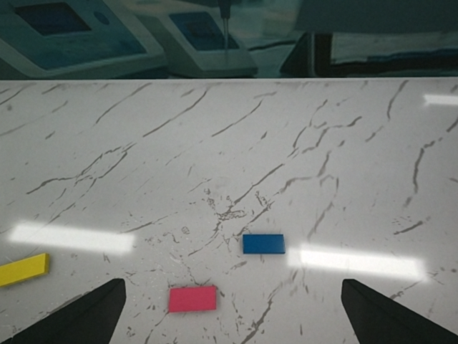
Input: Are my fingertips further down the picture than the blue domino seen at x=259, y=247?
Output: yes
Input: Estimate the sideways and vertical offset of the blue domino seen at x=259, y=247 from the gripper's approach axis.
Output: 0.030 m to the right, 0.055 m down
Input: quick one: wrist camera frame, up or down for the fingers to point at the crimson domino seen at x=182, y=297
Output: down
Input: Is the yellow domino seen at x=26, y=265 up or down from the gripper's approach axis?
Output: down
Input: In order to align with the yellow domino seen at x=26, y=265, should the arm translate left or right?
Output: left
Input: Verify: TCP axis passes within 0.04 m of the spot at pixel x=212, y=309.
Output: no
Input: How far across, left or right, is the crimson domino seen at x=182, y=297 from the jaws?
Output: 0.045 m to the left
